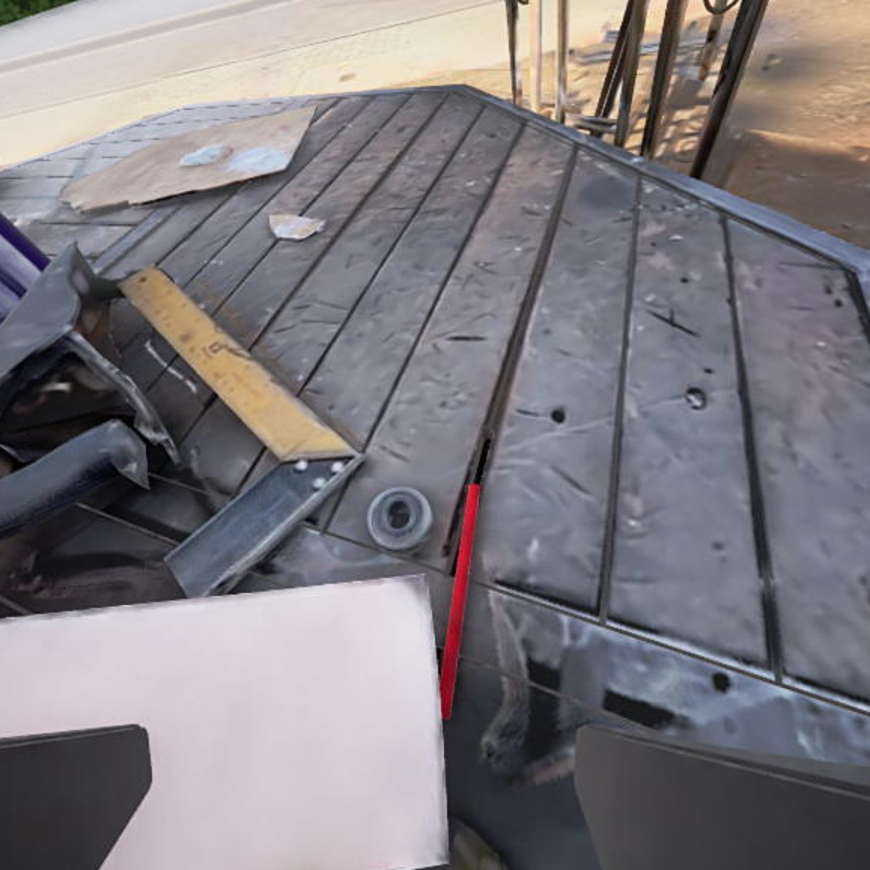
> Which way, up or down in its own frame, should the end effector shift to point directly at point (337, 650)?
down
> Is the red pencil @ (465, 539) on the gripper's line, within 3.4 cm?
No
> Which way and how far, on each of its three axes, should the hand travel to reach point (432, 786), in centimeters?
right by 1.3, down by 5.3, forward by 3.8
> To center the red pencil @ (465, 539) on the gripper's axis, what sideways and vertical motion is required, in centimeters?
right by 3.3, down by 3.6
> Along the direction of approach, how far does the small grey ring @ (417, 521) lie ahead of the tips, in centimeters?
16.5
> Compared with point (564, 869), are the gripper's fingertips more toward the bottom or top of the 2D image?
Top
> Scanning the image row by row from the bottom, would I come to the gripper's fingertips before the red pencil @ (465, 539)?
Yes
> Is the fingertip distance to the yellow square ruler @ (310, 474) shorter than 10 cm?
No
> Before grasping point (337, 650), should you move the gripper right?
No
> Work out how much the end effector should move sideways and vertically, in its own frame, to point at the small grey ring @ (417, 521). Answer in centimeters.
right by 0.6, down by 3.0
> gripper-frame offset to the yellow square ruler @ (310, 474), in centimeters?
left by 6.4, down by 1.1, forward by 19.4
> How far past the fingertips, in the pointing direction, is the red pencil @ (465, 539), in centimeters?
15.5
